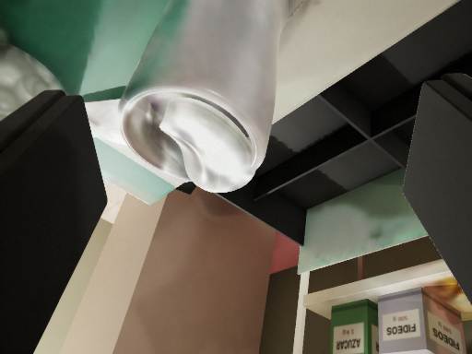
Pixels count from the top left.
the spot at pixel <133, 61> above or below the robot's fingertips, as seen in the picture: above
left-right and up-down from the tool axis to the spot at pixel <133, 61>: left 7.4 cm / down 4.1 cm
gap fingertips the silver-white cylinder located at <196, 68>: 7.7 cm
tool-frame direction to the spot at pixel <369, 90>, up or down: down
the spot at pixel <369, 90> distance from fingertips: 34.0 cm
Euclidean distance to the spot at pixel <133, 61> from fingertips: 22.6 cm
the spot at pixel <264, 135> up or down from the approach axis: down
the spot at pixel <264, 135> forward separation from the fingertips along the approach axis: 7.4 cm
